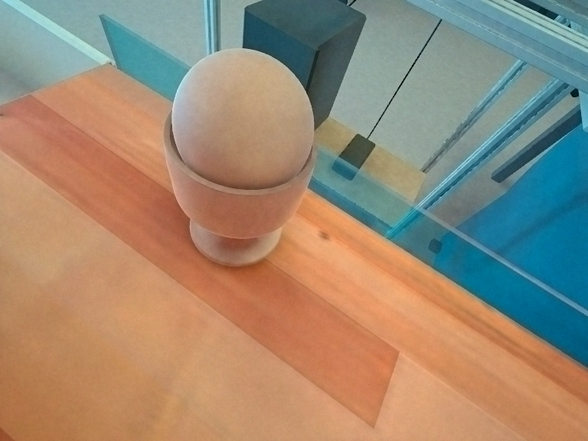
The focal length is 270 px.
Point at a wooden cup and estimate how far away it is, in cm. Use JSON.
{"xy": [251, 227], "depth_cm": 8.4}
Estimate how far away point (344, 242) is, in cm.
13.7
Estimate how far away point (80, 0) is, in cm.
111.0
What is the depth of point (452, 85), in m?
1.44
